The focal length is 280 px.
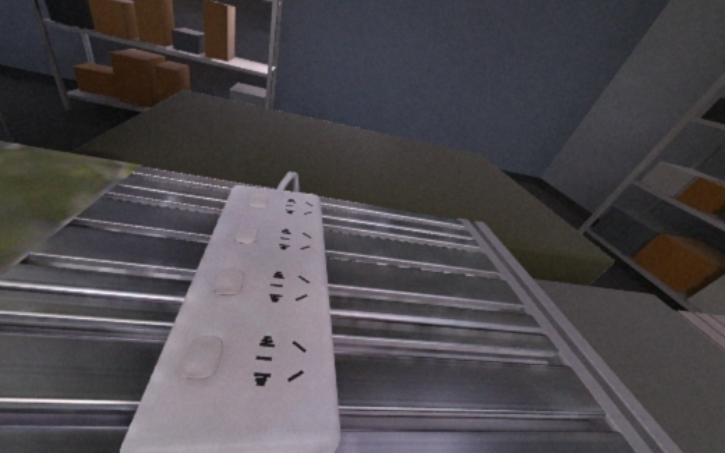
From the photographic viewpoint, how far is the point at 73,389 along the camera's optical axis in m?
0.105

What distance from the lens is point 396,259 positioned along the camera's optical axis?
0.828 ft

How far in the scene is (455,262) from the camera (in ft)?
0.902

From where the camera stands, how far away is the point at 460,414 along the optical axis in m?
0.157

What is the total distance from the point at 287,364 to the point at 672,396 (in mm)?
420

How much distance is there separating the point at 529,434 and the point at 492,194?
0.555 metres

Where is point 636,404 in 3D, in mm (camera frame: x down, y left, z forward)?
(118, -176, 198)

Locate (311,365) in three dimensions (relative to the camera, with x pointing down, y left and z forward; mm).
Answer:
(60, 23, 114)

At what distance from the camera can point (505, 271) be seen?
0.945 ft

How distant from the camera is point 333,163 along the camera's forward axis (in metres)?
0.548

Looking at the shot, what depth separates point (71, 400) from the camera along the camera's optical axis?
4.01 inches

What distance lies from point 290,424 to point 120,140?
503mm

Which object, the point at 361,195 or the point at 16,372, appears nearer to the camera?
the point at 16,372

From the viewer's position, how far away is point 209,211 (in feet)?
0.776

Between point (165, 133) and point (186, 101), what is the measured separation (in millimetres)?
211

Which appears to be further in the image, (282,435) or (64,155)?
(64,155)

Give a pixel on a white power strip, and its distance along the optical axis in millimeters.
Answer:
(191, 420), 86 millimeters

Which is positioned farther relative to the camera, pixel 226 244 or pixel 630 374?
pixel 630 374
